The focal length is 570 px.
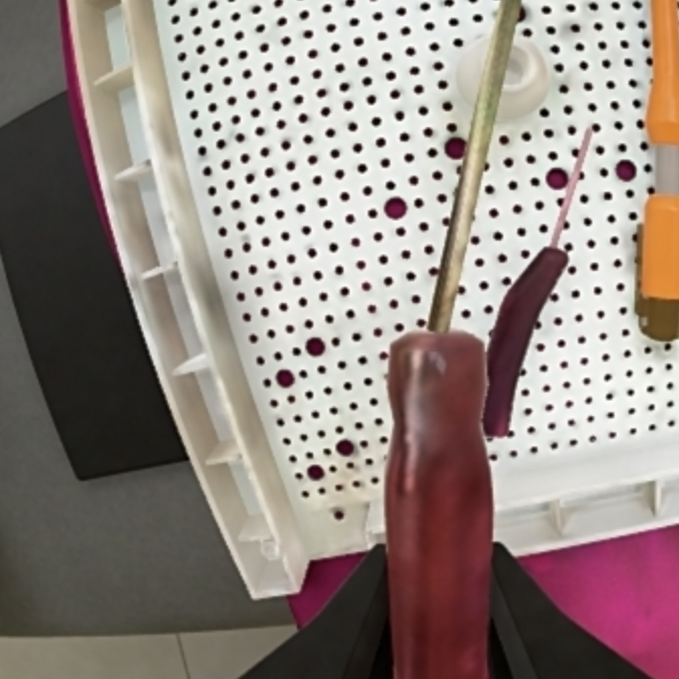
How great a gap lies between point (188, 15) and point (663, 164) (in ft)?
0.39

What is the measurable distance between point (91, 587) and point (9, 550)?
70 mm

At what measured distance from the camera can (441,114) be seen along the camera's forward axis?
12.4 cm

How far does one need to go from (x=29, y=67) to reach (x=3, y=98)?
0.86 inches

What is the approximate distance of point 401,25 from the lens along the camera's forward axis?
120 mm

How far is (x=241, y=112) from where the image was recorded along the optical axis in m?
0.13

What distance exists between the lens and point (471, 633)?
90 millimetres

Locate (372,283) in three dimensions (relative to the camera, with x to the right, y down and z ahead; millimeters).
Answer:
(8, -13, 136)

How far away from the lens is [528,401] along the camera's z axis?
0.447ft

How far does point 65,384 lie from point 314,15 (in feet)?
0.76

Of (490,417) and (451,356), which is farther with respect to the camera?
(490,417)

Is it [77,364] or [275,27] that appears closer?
[275,27]

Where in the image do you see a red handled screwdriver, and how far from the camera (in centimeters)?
(451,475), 8.3 centimeters

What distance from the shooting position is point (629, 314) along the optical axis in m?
0.13

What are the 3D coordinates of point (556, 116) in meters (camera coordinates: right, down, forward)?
(0.047, -0.053, 0.119)

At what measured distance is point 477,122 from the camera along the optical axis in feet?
0.28

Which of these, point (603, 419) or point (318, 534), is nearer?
point (603, 419)

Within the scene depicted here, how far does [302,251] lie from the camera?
137 mm
